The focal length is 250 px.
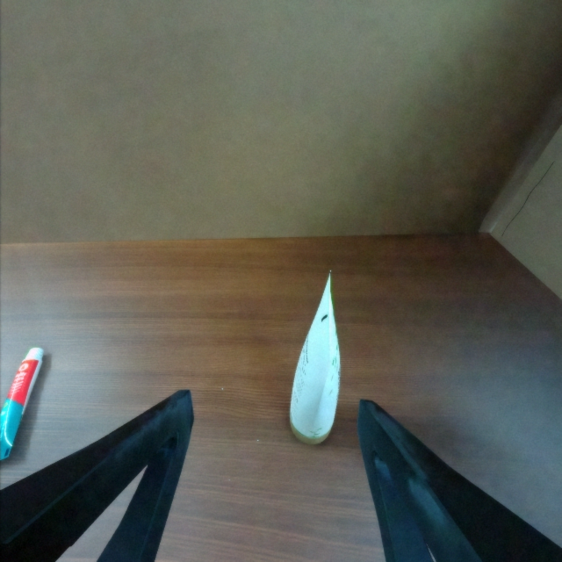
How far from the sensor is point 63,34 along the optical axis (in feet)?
1.148

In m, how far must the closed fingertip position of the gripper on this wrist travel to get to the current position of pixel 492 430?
0.334

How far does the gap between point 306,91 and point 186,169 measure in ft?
0.825

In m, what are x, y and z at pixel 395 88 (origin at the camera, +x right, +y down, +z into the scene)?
(0.179, -0.301, 0.389)

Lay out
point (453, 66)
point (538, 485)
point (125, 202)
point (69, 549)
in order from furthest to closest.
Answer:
1. point (125, 202)
2. point (453, 66)
3. point (538, 485)
4. point (69, 549)

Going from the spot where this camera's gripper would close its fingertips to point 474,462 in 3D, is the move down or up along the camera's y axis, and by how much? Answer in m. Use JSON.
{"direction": "down", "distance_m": 0.145}

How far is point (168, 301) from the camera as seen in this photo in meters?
0.444

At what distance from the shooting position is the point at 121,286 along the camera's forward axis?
476 millimetres

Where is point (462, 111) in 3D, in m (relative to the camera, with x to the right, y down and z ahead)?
(0.299, -0.279, 0.411)

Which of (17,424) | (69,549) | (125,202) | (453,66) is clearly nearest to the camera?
(69,549)

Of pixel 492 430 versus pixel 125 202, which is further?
pixel 125 202

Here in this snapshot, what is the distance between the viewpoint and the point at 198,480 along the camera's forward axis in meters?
0.260

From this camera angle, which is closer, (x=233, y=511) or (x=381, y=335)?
(x=233, y=511)

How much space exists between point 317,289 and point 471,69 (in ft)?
1.333

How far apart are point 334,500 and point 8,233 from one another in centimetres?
82.5

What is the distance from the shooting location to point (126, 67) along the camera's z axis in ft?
1.225

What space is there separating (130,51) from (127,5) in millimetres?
47

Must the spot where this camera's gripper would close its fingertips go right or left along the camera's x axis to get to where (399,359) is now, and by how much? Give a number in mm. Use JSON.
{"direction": "right", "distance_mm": 169}

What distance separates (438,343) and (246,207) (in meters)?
0.426

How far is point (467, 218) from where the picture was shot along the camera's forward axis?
1.792ft

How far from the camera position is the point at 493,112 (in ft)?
1.352

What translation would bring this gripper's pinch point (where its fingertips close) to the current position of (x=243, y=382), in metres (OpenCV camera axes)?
(-0.048, 0.088, 0.242)

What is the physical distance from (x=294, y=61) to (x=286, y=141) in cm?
10.8

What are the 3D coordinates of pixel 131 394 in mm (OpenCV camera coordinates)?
(-197, 149, 327)

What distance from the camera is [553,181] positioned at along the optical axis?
1.405 feet

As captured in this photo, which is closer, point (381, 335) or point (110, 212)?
point (381, 335)

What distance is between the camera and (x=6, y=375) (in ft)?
1.155
